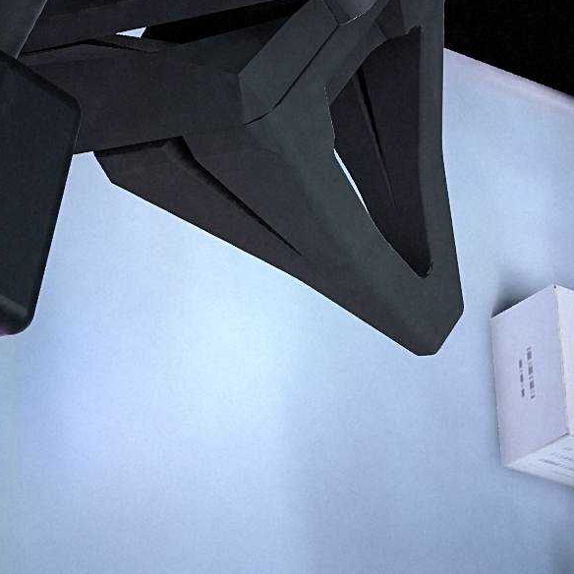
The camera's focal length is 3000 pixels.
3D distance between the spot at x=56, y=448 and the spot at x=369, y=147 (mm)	216
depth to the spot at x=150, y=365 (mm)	793
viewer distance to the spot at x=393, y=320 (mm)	563
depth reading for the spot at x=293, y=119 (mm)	515
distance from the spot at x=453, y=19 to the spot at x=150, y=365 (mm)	1374
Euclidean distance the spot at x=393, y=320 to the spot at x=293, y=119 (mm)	62
